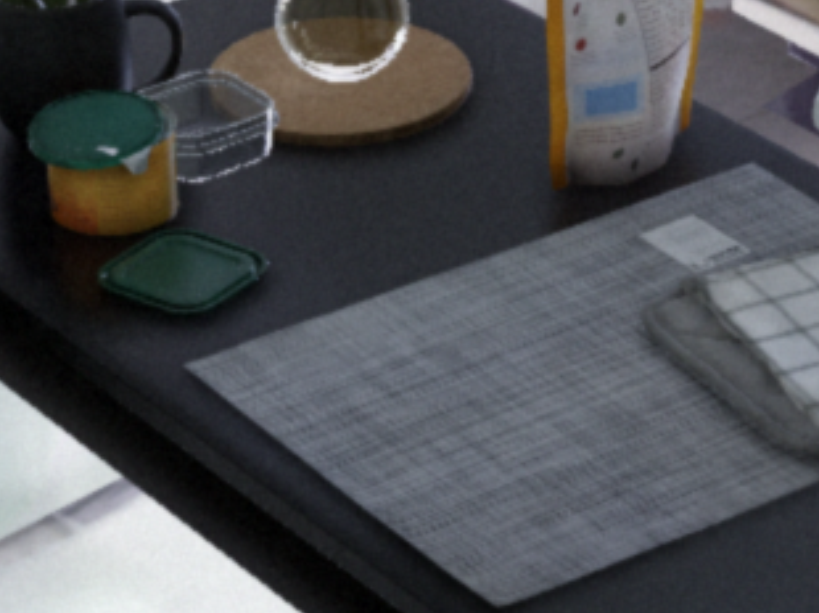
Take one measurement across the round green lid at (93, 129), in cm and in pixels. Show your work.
Real size: about 8.9 cm
Endpoints: (29, 129), (163, 129)
Size in pixels = 163 - 29 = 134 px
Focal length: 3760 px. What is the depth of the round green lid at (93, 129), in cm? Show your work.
Depth = focal length * real size / size in pixels = 3760 * 8.9 / 134 = 249.7 cm
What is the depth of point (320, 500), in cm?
215.8
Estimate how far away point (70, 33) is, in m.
2.478
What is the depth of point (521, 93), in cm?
259.9
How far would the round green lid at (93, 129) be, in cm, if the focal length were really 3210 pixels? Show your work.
Depth = focal length * real size / size in pixels = 3210 * 8.9 / 134 = 213.2 cm
